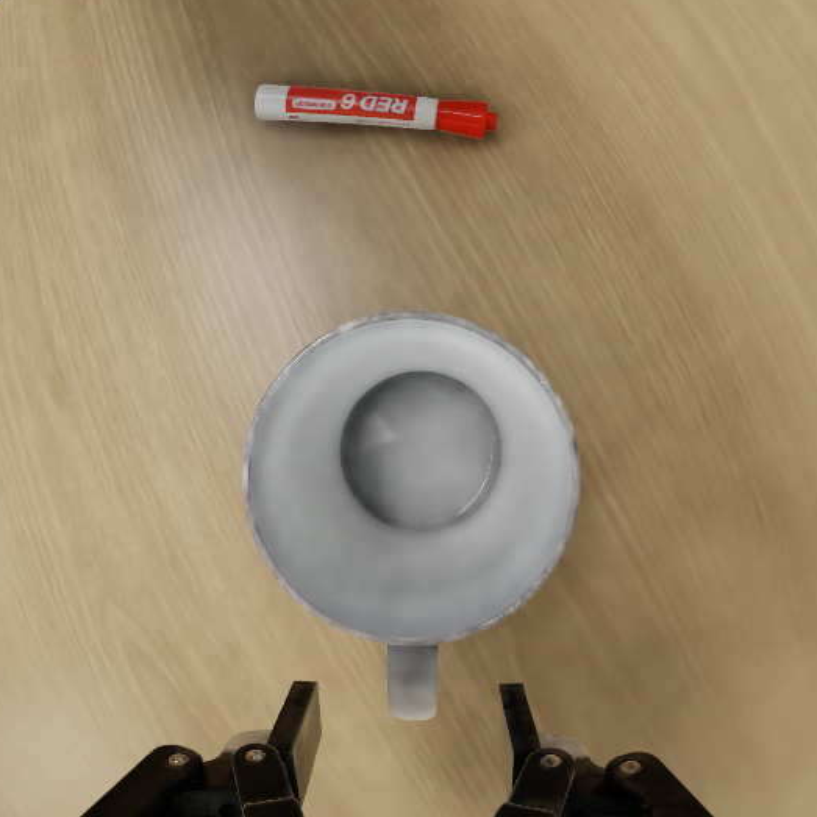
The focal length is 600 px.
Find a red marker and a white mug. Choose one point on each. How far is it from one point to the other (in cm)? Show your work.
Red marker: at (391, 108), depth ≈ 27.1 cm
White mug: at (364, 511), depth ≈ 25.7 cm
Gap in the image plane ≈ 18.8 cm
Depth gap = 27.1 − 25.7 = 1.4 cm
Total distance = √(gap in the image plane² + depth gap²) = √(18.8² + 1.4²) = 18.9 cm
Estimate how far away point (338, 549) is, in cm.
19.9
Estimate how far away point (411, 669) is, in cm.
15.9
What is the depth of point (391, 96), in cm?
27.2
